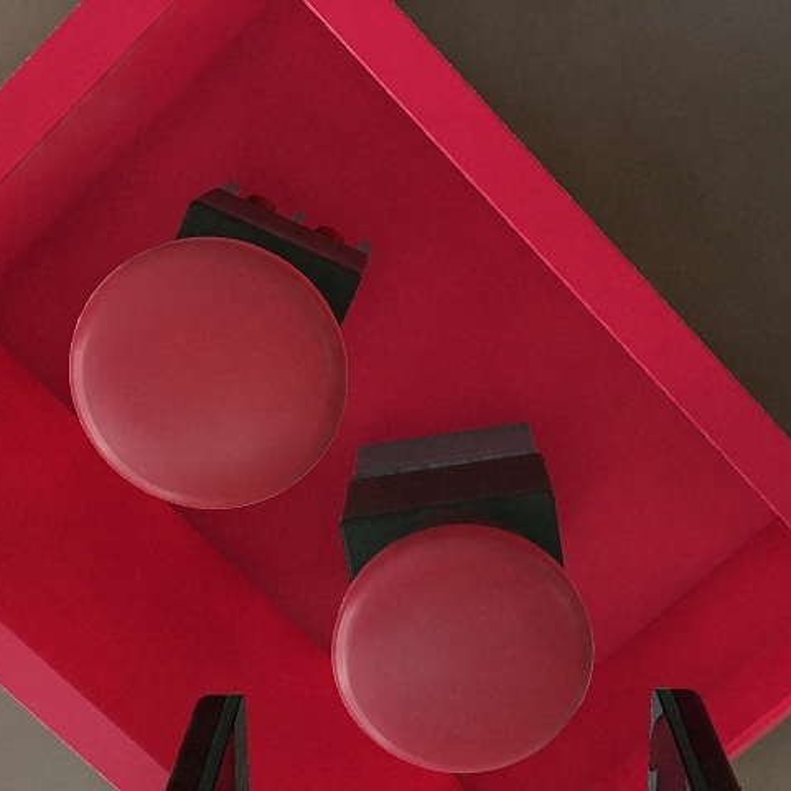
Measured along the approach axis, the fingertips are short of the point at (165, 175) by 84 millimeters.
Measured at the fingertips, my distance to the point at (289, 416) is 51 millimeters.
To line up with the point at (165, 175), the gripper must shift left.
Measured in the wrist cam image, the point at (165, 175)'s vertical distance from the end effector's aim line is 71 millimeters up.
